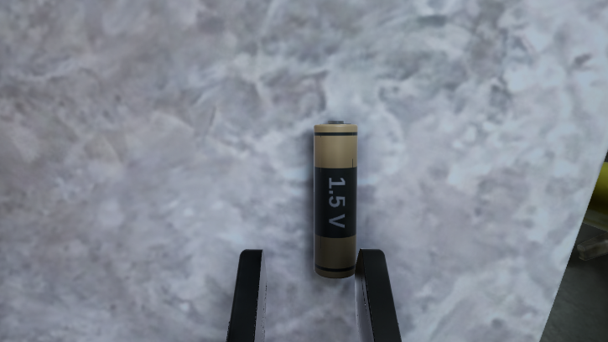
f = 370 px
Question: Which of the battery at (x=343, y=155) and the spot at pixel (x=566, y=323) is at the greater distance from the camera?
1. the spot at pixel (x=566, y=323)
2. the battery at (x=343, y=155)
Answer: 1.

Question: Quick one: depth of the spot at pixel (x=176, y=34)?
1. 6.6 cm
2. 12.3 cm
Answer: 2.

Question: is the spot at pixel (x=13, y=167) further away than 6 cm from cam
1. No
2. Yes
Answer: 2.

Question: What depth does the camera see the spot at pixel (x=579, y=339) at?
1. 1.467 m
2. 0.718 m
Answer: 2.

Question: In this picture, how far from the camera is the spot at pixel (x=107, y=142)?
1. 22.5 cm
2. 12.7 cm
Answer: 2.

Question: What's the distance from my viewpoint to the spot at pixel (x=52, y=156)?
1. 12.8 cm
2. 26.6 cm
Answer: 1.

